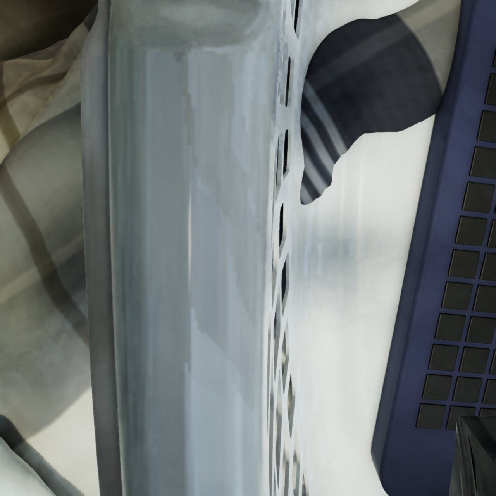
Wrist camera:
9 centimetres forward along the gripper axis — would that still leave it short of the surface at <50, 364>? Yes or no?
yes

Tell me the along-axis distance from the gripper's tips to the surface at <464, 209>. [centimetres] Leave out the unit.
21.4

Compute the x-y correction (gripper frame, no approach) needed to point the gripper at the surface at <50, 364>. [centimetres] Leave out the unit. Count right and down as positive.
(-9.9, 7.9)

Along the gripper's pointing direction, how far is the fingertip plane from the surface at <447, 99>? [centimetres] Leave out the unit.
22.4

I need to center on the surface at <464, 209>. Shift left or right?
right

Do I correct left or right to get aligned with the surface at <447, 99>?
right

